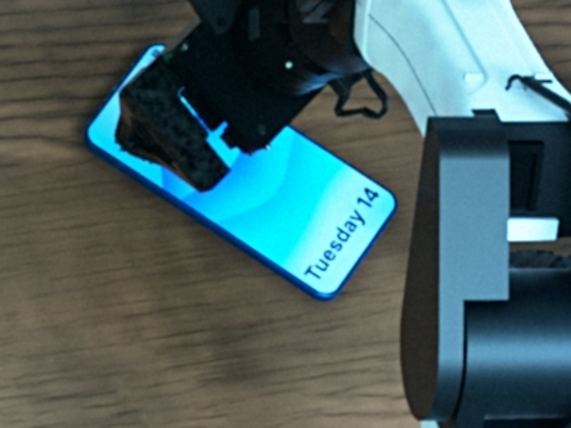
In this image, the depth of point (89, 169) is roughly 2.22 metres.
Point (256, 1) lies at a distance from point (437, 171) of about 0.35 metres.
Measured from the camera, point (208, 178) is 2.09 metres away.
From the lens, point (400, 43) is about 1.87 metres away.
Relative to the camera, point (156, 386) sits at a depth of 2.17 metres.
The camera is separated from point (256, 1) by 2.07 metres.
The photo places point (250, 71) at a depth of 2.08 metres.
